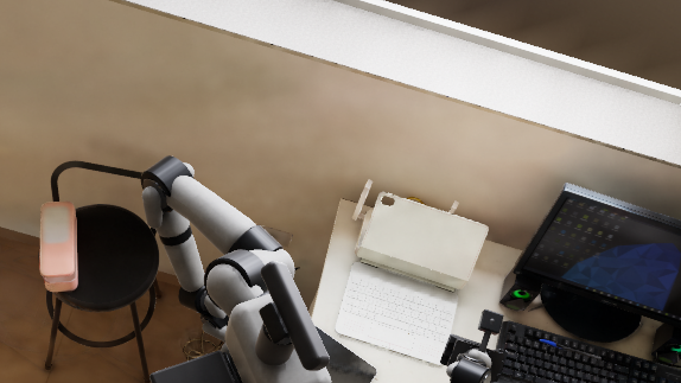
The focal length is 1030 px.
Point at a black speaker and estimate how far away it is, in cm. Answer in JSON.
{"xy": [672, 346], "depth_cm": 232.1}
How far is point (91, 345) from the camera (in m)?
2.73
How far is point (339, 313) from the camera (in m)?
2.27
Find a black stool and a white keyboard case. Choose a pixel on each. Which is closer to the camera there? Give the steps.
Black stool: at (113, 236), depth ≈ 256.0 cm
White keyboard case: at (421, 308), depth ≈ 230.8 cm
Comparison: 230.8 < 256.0
Closer: white keyboard case
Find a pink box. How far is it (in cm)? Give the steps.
Location: (52, 269)
Opposite edges: (57, 201), (59, 291)
Size in the image = sqrt((59 - 57)^2 + (291 - 201)^2) = 90 px
Actual size ≈ 22.3 cm
Depth = focal length * actual size / size in the image = 1030 * 22.3 / 90 = 255.2 cm
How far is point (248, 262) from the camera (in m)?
1.72
